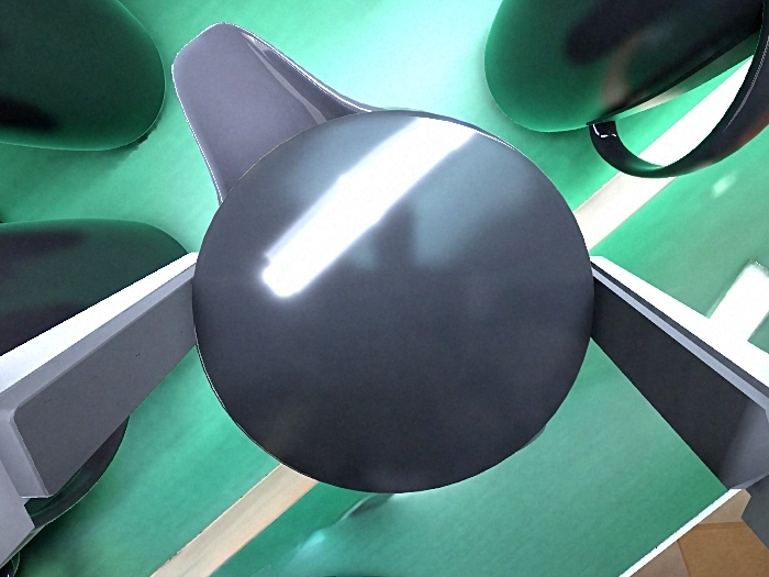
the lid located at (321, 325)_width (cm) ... 7.6
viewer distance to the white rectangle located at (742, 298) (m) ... 0.350
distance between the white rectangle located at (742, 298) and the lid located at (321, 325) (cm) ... 44.5
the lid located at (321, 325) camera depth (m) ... 0.064
